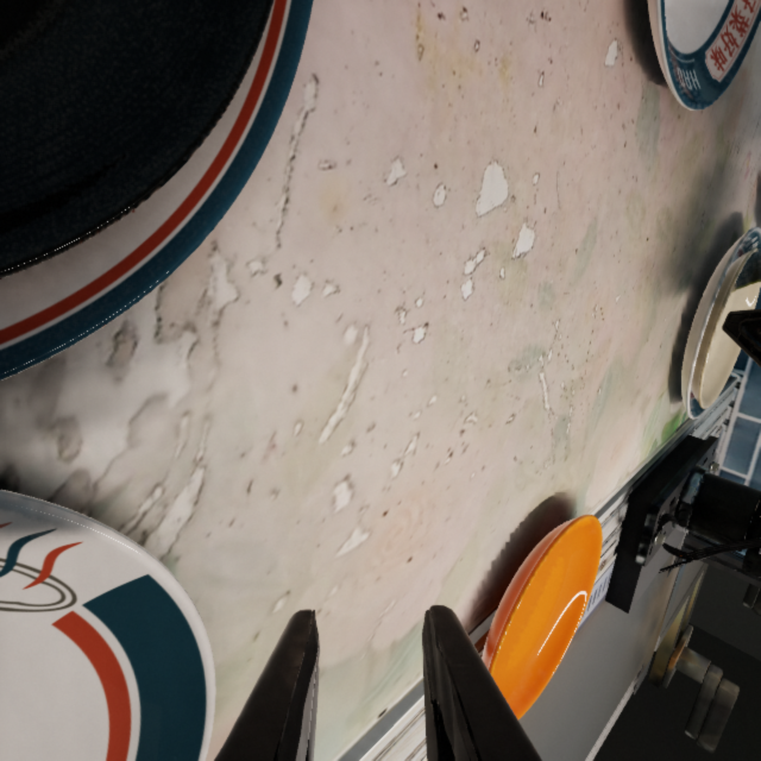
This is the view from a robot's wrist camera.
| range to the orange plate at pixel (559,593) from gripper tips | 13.9 in. |
| three-part fingertip move to the spot at (577,244) | 4.1 in right; 1.0 in up; 7.8 in forward. |
| end effector to the plate at pixel (692,351) axial | 12.9 in. |
| the plate at pixel (692,351) left-right offset from the fingertips | 10.5 in right. |
